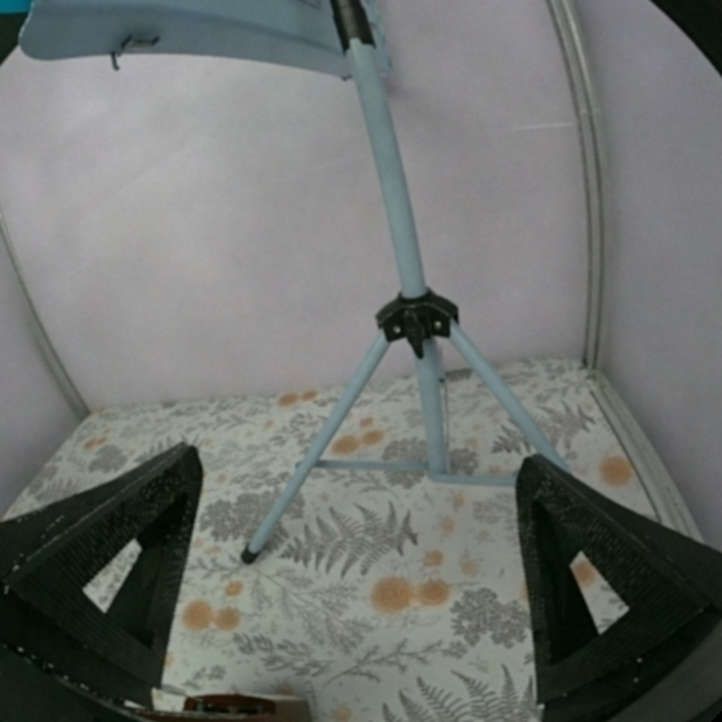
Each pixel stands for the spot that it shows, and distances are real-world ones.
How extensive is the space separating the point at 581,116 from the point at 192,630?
0.789 m

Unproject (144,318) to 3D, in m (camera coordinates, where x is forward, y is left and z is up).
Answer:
(0.615, 0.424, 0.081)

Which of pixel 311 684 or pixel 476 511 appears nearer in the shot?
pixel 311 684

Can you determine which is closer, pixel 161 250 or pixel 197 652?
pixel 197 652

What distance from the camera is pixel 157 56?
0.357 metres

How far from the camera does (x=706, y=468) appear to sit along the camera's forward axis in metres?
0.259

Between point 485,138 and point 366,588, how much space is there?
56.4 centimetres

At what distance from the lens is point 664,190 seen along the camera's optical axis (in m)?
0.281

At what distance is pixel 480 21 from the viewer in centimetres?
31.5

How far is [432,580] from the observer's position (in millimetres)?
305

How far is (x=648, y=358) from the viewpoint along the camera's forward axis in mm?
391

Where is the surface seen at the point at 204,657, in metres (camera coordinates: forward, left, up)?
(0.254, 0.154, -0.304)

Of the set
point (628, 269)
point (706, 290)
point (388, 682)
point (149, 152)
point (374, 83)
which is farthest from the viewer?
point (149, 152)

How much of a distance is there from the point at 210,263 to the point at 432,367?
431 millimetres

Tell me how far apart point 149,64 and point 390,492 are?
2.405ft

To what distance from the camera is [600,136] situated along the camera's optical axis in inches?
13.95

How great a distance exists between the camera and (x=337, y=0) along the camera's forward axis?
15.3cm

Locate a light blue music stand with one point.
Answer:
(313, 11)
